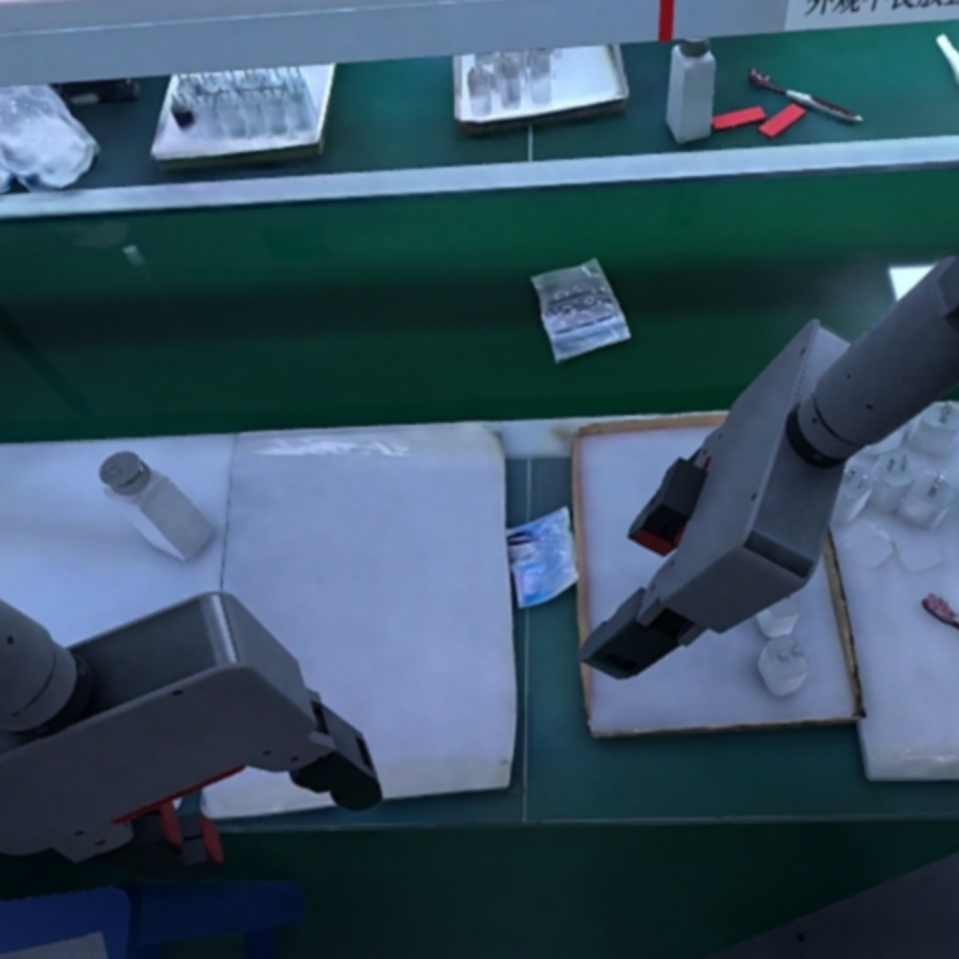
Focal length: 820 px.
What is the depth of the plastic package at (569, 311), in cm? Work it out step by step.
Real span ≈ 9.6 cm
Endpoints: (543, 320), (615, 296)
Apparent span = √((615 - 543)² + (320 - 296)²) = 76 px
Depth = focal length × real span / apparent span = 820 × 9.6 / 76 = 103.6 cm
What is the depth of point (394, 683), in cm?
79.7
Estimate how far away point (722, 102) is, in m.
1.194
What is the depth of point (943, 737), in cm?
74.2
